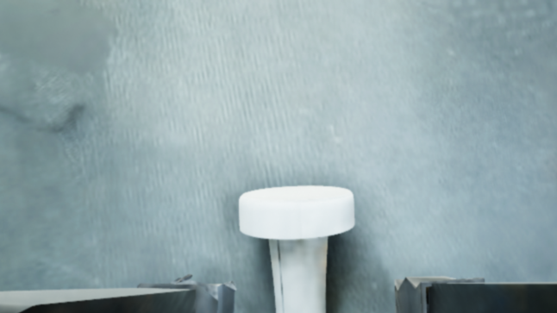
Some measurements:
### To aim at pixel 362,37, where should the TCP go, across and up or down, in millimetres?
right by 16 mm, then up by 81 mm

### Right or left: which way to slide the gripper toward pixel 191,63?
left

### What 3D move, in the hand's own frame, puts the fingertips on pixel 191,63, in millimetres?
left by 43 mm, then up by 72 mm, then forward by 27 mm

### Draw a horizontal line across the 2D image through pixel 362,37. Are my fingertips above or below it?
below

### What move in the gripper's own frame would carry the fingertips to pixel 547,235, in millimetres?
right by 76 mm, then up by 14 mm, then forward by 13 mm

